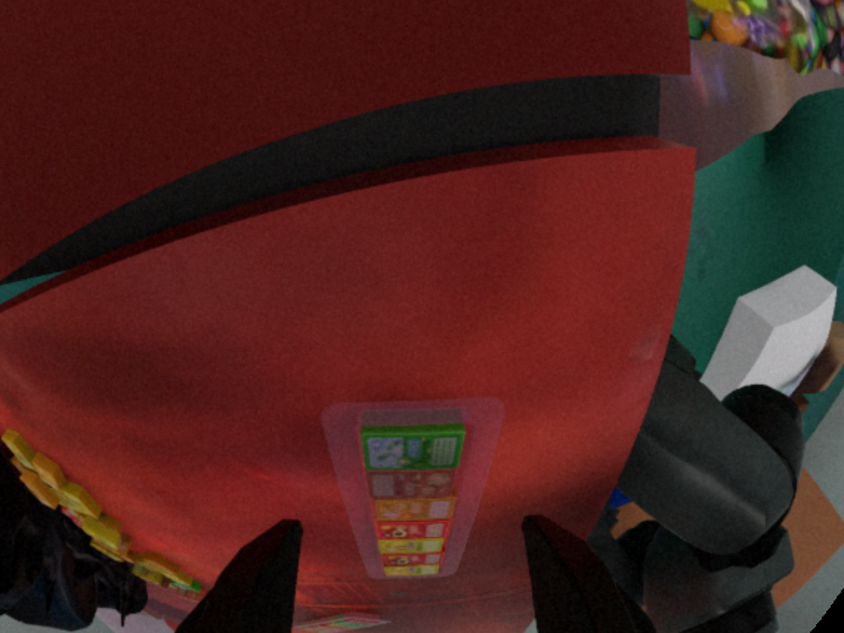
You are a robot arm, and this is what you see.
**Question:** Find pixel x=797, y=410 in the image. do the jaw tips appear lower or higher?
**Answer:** Lower

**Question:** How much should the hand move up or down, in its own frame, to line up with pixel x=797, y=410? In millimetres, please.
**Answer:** 39mm down

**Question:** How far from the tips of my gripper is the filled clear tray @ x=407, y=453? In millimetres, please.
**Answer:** Around 19mm

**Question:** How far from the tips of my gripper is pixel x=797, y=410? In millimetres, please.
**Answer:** Around 286mm

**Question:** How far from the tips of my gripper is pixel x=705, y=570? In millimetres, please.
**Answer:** Around 272mm

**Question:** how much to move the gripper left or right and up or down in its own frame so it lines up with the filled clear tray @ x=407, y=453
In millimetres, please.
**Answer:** 1mm to the left / 16mm up

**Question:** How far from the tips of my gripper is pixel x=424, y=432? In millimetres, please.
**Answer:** Around 26mm

